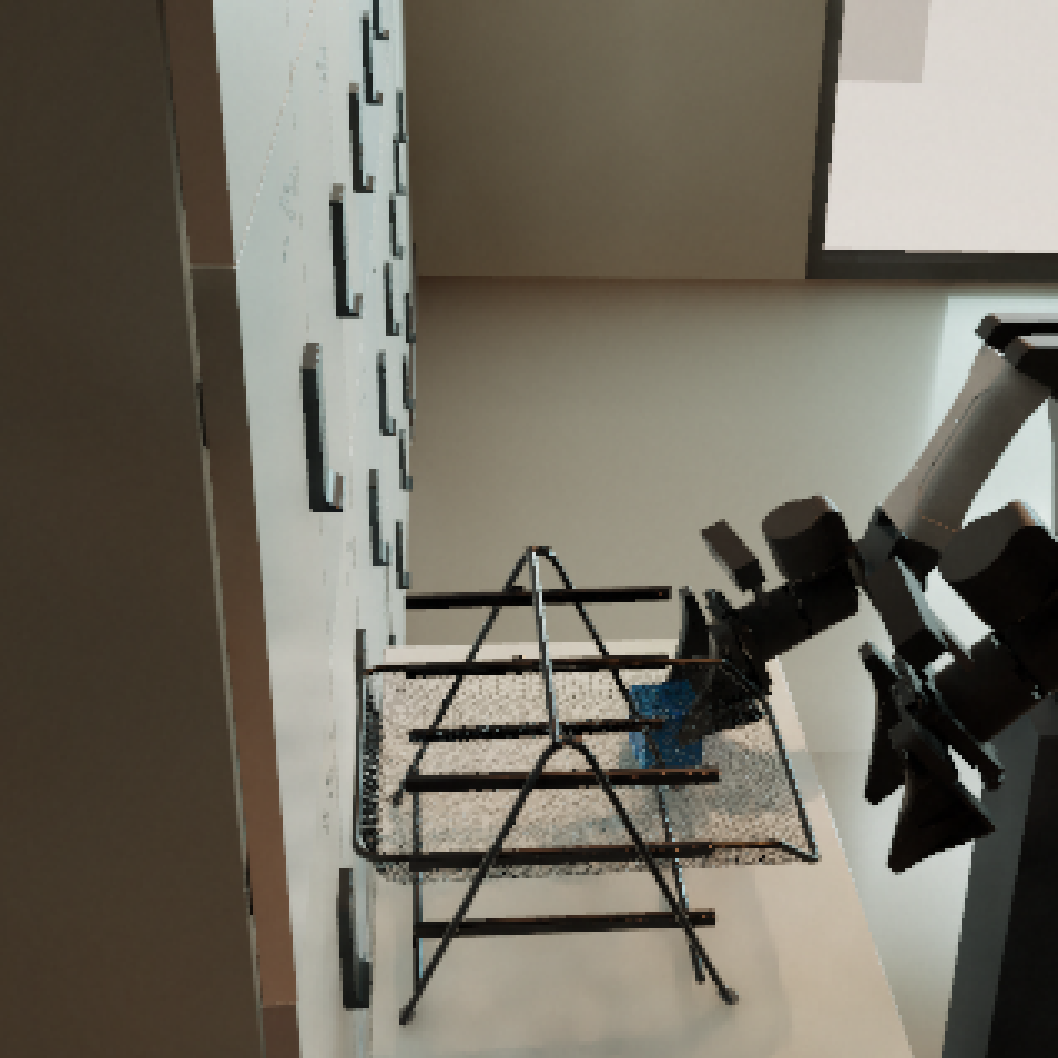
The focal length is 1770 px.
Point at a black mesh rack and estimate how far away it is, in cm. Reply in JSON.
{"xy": [687, 776], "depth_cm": 126.0}
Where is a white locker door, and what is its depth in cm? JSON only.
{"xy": [241, 311], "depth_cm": 82.1}
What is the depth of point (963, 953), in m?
2.020
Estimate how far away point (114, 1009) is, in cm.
100.0
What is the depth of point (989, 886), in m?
1.912
